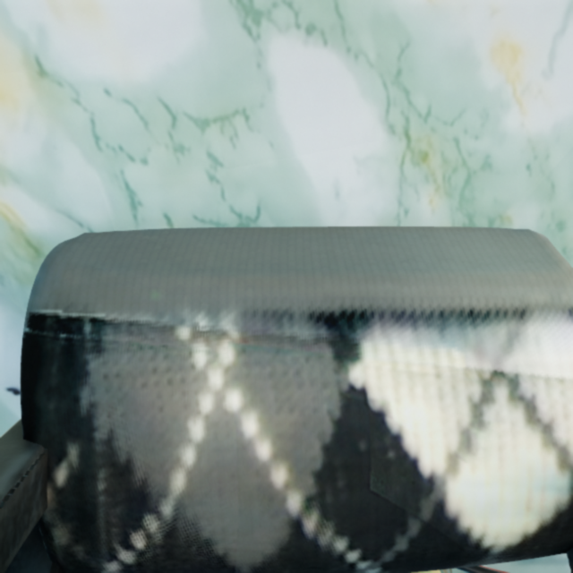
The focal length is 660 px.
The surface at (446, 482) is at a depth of 9 centimetres.
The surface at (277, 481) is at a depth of 9 centimetres.
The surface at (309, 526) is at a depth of 9 centimetres.
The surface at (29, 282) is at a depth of 19 centimetres.
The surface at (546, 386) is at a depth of 9 centimetres.
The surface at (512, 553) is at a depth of 10 centimetres.
